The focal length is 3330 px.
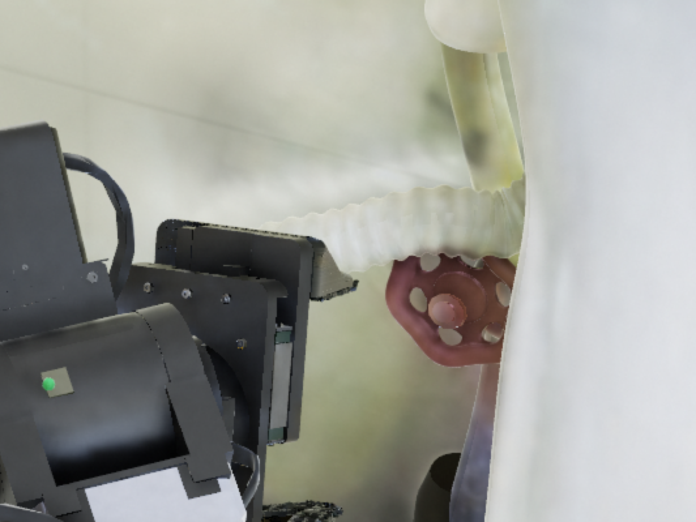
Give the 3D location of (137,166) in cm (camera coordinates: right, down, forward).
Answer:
(-9.6, -4.3, 152.0)

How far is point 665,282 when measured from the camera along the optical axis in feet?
3.664

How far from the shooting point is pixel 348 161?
4.837 ft

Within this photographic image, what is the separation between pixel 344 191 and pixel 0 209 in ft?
1.516

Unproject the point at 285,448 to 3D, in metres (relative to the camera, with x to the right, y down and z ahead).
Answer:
(-0.030, 0.091, 1.608)

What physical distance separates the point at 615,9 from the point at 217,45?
0.446 meters

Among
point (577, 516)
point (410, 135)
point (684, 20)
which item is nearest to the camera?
point (684, 20)

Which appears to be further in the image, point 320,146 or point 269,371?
point 320,146

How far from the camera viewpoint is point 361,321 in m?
1.536

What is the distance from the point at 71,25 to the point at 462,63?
24.4 centimetres

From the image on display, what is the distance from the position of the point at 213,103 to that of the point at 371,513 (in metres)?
0.248

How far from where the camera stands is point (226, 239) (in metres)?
1.153

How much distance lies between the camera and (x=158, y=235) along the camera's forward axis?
1.178 metres

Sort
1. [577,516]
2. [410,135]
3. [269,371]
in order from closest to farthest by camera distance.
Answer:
1. [269,371]
2. [577,516]
3. [410,135]

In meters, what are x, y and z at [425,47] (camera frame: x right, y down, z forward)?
(0.033, -0.091, 1.417)

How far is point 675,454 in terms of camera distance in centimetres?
118.0

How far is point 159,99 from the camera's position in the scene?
4.885ft

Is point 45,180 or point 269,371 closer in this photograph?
point 45,180

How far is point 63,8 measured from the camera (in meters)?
1.473

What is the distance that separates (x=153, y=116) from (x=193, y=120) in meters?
0.020

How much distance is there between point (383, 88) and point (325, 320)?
0.148m

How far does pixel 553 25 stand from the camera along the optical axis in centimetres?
105.3

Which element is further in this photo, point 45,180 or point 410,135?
point 410,135
